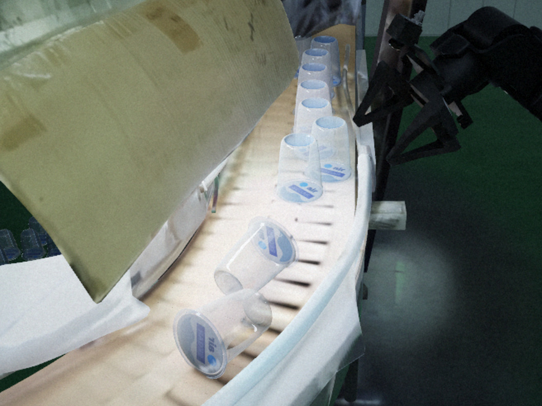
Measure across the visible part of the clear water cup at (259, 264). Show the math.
Actual size ~ 5.9 cm
Edges: (233, 245), (275, 276)
Size in pixels = sqrt((275 - 233)**2 + (276 - 245)**2) = 52 px
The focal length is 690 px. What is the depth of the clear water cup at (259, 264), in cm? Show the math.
Depth = focal length * actual size / size in pixels = 690 * 5.9 / 52 = 78.3 cm
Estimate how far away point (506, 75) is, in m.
0.77
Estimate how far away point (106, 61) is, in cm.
60.8
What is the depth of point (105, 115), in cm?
58.5
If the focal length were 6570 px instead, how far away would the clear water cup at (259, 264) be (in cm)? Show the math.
Depth = focal length * actual size / size in pixels = 6570 * 5.9 / 52 = 745.4 cm
